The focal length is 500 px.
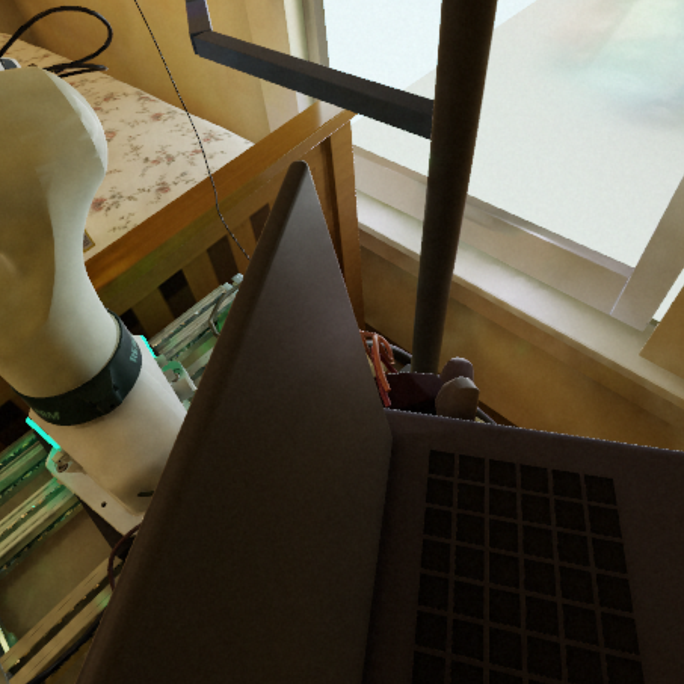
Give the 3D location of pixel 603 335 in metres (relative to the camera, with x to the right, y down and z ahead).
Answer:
(0.497, -0.016, 0.996)

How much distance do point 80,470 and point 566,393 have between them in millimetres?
1026

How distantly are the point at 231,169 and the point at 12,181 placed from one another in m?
0.458

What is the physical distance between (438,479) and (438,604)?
7.5 cm

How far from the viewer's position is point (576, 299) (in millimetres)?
1051

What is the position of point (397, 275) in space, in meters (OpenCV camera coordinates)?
(0.149, -0.185, 1.368)

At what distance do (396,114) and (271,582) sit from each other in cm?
31.5

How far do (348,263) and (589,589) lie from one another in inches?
33.92

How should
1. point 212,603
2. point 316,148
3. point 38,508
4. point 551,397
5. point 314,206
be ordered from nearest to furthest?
point 212,603 < point 314,206 < point 38,508 < point 316,148 < point 551,397

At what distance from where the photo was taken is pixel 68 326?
0.420 meters

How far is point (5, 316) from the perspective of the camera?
0.391 metres

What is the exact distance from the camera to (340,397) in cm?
23.9

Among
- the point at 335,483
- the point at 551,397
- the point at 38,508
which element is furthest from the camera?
the point at 551,397

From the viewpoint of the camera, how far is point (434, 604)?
31.1 cm

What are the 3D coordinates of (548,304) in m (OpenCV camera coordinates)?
(0.419, -0.081, 1.049)

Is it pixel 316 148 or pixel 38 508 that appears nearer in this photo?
pixel 38 508

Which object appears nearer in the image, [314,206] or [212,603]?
[212,603]

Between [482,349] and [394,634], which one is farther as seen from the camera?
[482,349]

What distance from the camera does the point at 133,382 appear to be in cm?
49.9

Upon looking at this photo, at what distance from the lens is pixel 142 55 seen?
1.589 metres

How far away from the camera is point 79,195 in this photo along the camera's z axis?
0.368 metres

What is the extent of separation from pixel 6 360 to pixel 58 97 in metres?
0.219

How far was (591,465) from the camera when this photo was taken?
0.355 meters
